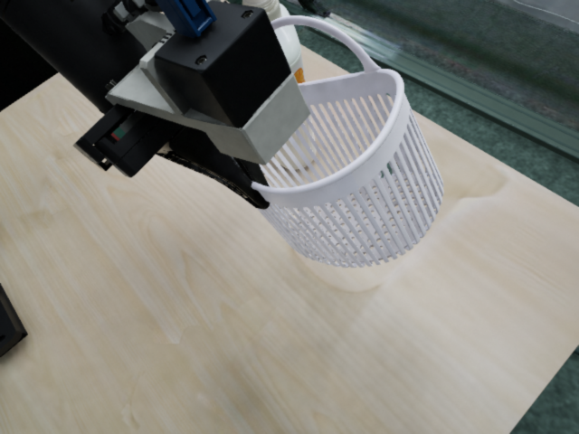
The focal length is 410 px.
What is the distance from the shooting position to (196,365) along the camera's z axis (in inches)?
16.70

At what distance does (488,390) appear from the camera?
37.2cm

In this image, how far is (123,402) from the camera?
1.371 feet

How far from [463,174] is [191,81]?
424 mm

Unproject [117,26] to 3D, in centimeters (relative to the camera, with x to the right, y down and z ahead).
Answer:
(-7.2, -8.0, 17.2)

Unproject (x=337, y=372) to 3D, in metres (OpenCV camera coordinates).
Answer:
(0.047, 0.151, 0.399)

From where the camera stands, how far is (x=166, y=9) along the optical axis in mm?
124

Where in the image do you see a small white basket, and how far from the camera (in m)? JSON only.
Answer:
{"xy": [366, 166], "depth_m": 0.207}

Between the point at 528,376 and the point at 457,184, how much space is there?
0.211 meters

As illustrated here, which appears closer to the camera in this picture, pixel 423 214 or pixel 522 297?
pixel 423 214

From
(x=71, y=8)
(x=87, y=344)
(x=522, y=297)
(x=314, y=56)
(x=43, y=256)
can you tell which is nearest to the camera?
(x=71, y=8)

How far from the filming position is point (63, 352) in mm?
454

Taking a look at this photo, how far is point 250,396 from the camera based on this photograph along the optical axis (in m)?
0.402

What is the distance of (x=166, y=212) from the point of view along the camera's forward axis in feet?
1.716

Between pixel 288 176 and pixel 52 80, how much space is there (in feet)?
1.843

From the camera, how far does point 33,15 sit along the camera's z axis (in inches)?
6.86

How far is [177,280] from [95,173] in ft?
0.723

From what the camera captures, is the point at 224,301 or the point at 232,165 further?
the point at 224,301
